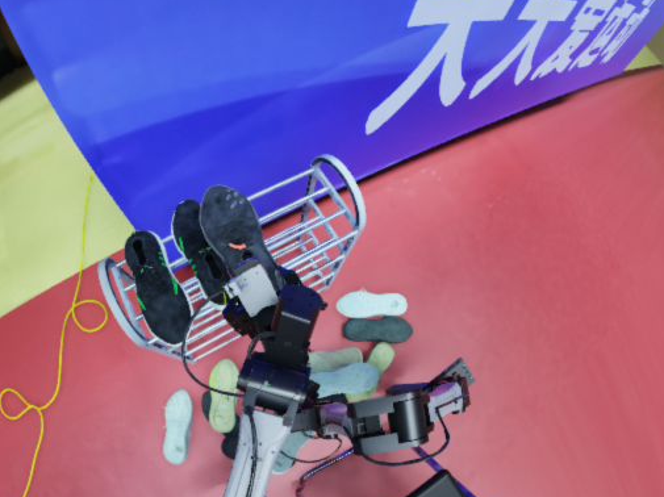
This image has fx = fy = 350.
Is the point at column 230, row 422 in front of the grey metal shoe rack @ column 329, row 159, as seen from the camera?
=> No.
What's the depth of the point at column 410, row 34 in this frame?
=> Approximately 76.0 cm.
depth from camera for the point at column 405, row 136
=> Approximately 128.9 cm.
At what distance from the camera does the point at column 267, row 349 appear?
=> Approximately 43.0 cm.
Q: distance between the point at column 267, row 349 and the grey metal shoe rack @ column 329, row 159?
=> Approximately 50.3 cm.
Give me the depth of the point at column 475, row 92.
=> Approximately 127.0 cm.
